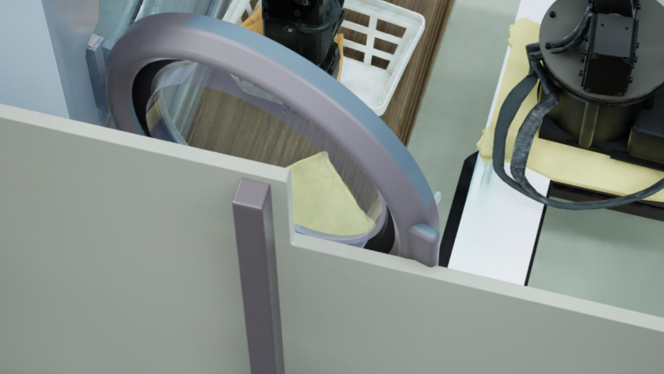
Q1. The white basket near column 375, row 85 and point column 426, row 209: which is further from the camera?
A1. the white basket near column 375, row 85

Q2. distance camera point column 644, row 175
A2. 1.304 m

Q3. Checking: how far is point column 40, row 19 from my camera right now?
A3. 1.089 m

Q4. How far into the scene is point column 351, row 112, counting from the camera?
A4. 1.074 m

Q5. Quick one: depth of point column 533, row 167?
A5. 1.310 m

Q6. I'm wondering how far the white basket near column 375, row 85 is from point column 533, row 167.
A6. 0.200 m

